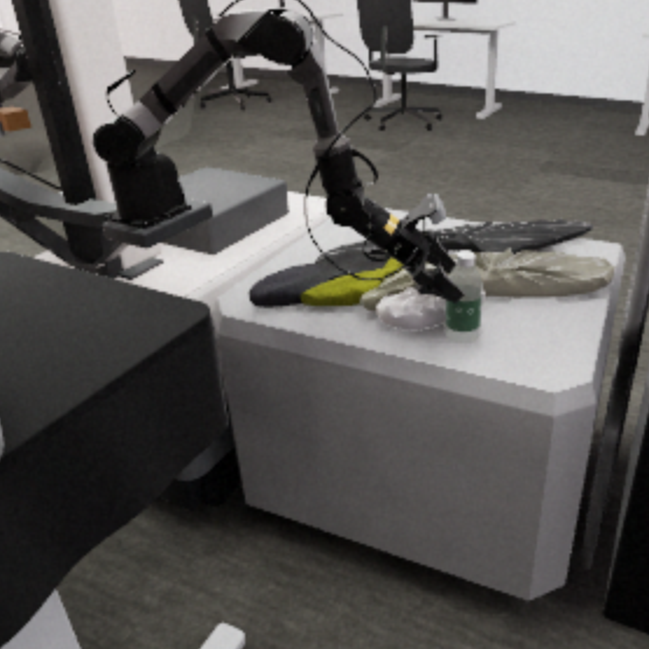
> Could you estimate how far the dark grey cloth at 288,288 is from the camera in mm? Return JSON.
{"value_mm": 1161}
> What depth does the camera see the water bottle at 468,309 at in mm? Return JSON.
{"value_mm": 986}
> Distance of the water bottle at 468,309 relative to the dark grey cloth at 288,288 in mm? Return JSON.
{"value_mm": 354}
> How far apart, point to point, are the spot at pixel 213,484 and the spot at pixel 218,213 in mm? Return JSON.
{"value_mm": 619}
> What's the depth of the spot at pixel 381,582 in this frame in mm? Return JSON.
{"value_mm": 1303}
> Which has the larger distance to the camera, the spot at pixel 50,514 or the spot at pixel 218,213? Return JSON.
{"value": "spot at pixel 218,213"}
> From the camera, how far is the spot at pixel 386,318 in mm? Return JSON.
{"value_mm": 1073}
